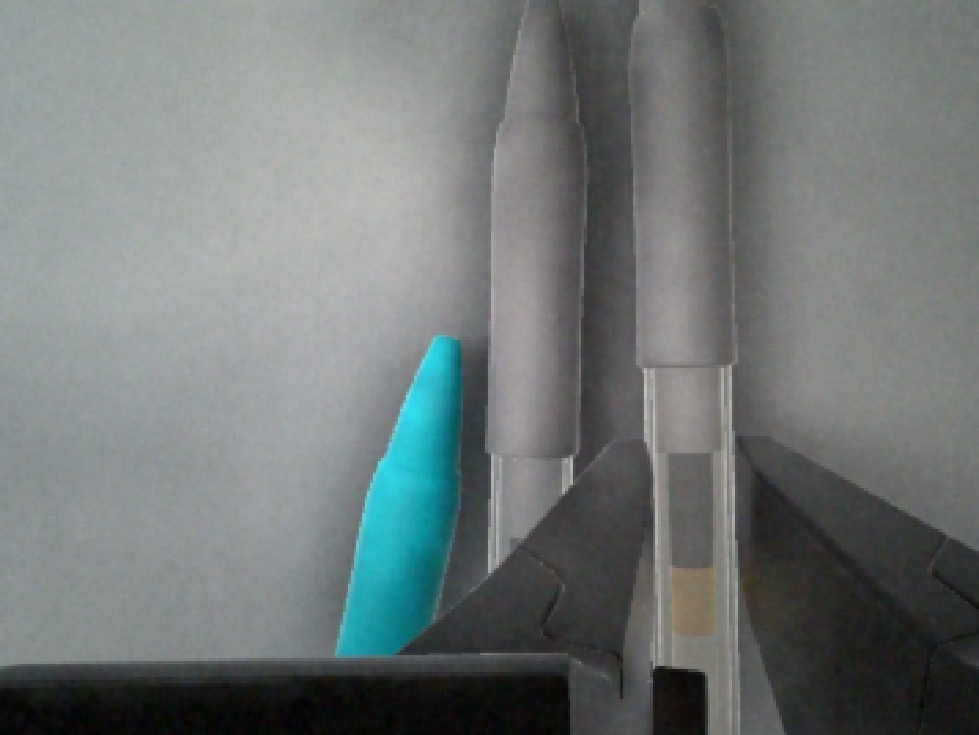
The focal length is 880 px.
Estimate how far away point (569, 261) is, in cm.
10.6
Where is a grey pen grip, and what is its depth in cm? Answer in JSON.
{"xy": [686, 281], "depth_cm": 9.9}
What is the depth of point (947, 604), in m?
0.062
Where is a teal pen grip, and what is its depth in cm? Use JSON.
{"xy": [390, 621], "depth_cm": 10.7}
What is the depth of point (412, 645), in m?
0.058
